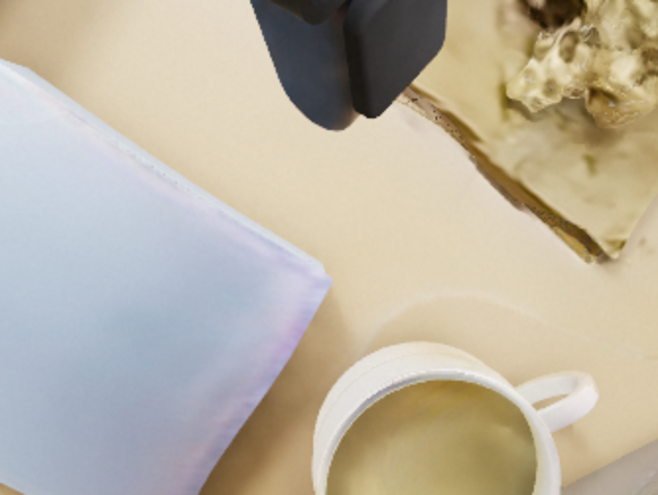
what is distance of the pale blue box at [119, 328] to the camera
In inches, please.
About 9.4 inches.
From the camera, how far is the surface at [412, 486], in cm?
I'd say 23.1 centimetres.
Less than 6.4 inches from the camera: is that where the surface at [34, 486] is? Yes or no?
no
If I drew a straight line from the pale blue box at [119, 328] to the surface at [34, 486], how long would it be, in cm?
approx 6.7 centimetres
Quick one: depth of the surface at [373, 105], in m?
Maybe 0.096 metres.
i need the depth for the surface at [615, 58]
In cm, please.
Roughly 23.5 centimetres.
